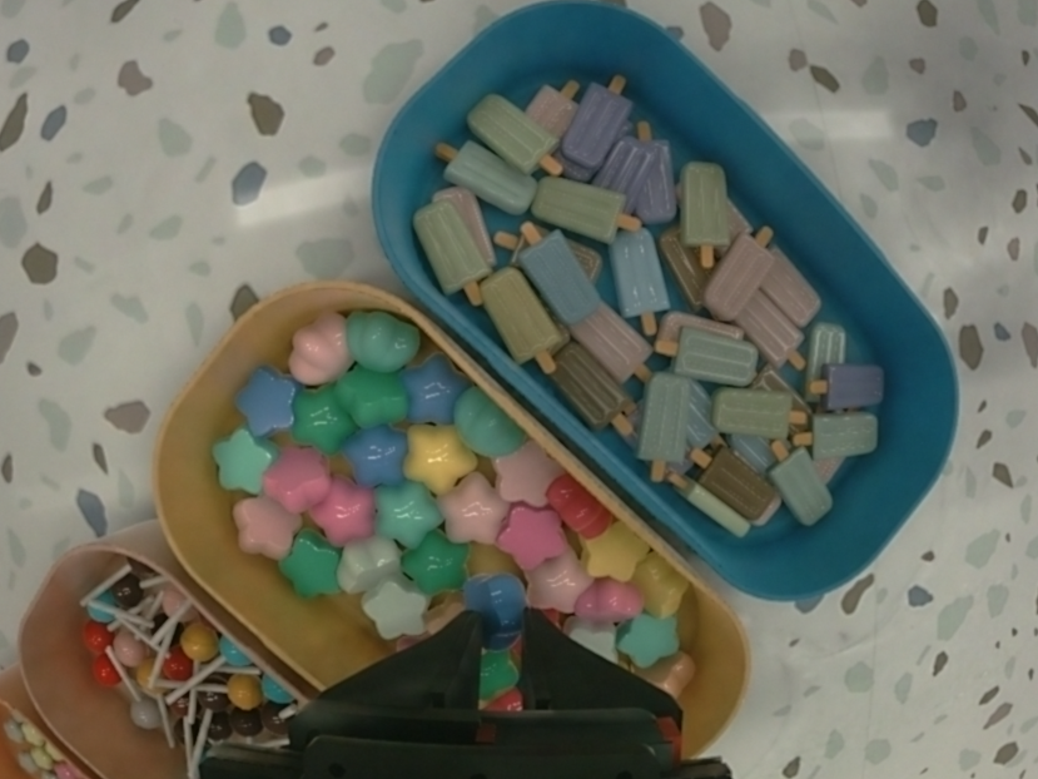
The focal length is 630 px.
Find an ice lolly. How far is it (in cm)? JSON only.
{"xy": [471, 264], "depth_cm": 18.5}
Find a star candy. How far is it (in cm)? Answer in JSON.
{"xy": [476, 515], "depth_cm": 18.9}
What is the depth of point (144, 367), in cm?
19.7
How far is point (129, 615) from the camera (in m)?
0.183
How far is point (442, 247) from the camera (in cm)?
18.5
